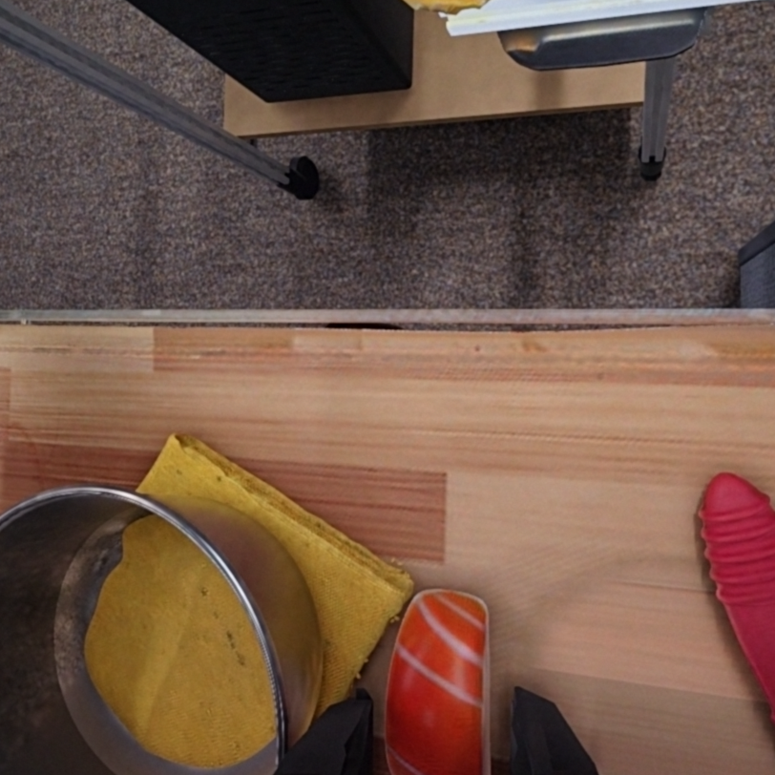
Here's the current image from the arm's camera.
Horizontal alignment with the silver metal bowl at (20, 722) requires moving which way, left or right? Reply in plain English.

That's left.

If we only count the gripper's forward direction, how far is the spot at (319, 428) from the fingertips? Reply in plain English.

Roughly 4.0 centimeters.

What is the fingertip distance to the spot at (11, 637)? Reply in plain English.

My estimate: 14.5 centimeters.

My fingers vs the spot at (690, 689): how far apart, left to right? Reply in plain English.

Roughly 7.2 centimeters right for the spot at (690, 689).

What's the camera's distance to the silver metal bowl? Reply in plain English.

The depth is 20.1 centimeters.

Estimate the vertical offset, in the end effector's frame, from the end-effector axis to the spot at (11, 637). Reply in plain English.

The gripper's vertical error to the spot at (11, 637), expressed in its own frame, is 1.5 centimeters up.

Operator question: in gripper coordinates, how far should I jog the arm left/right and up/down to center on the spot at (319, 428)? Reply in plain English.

Move the gripper 4.4 centimeters left and 8.2 centimeters up.

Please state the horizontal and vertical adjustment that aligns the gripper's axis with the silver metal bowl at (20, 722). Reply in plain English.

It's 13.7 centimeters left and 1.2 centimeters down.

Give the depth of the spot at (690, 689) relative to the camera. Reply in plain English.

Close to 18.2 centimeters.

